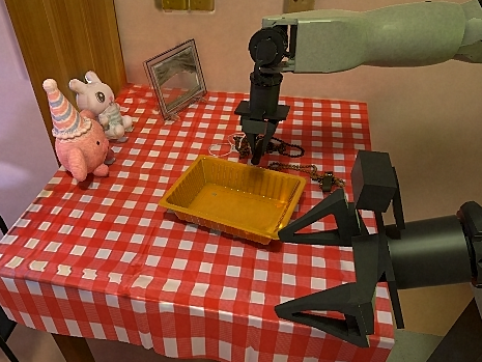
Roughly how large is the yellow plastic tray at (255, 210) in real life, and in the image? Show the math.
True size ≈ 25.8 cm
Opposite edges: (178, 179), (292, 213)
Apparent size = √((292 - 178)² + (213 - 179)²) = 119 px
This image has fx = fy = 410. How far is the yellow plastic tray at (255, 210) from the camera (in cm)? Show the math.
Depth = focal length × true size / apparent size = 410 × 25.8 / 119 = 88.9 cm
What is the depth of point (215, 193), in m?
0.937
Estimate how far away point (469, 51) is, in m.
0.704
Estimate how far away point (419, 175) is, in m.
1.347
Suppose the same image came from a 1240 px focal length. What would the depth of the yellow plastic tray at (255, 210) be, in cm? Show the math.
Depth = focal length × true size / apparent size = 1240 × 25.8 / 119 = 268.8 cm
